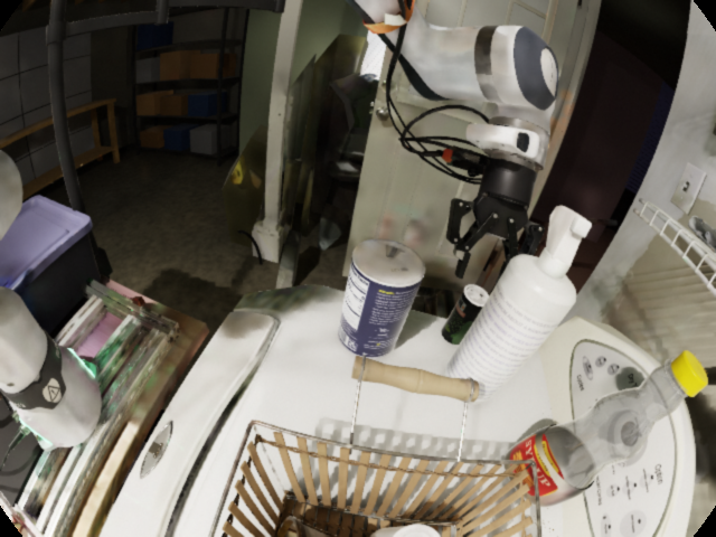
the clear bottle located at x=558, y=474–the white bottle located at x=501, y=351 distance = 153 millimeters
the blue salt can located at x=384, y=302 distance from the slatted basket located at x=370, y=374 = 107 millimeters
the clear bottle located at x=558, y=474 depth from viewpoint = 197 millimeters
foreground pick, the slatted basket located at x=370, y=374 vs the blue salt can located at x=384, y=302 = the slatted basket
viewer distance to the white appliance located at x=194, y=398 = 333 millimeters
